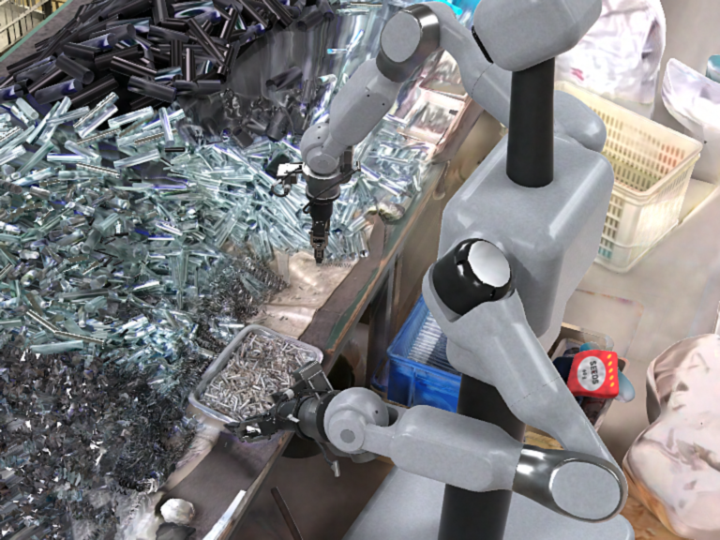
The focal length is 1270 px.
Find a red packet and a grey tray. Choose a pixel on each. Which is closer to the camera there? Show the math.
Red packet: pixel (586, 373), depth: about 282.5 cm
Grey tray: pixel (224, 356), depth: about 244.8 cm
Comparison: 244.8 < 282.5
Closer to the camera: grey tray
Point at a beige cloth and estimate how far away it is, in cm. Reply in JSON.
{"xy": [300, 271], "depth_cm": 269.9}
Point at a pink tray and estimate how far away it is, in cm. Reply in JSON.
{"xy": [426, 114], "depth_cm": 313.8}
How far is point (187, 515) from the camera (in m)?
2.161
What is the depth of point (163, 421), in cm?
229.2
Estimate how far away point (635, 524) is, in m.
2.857
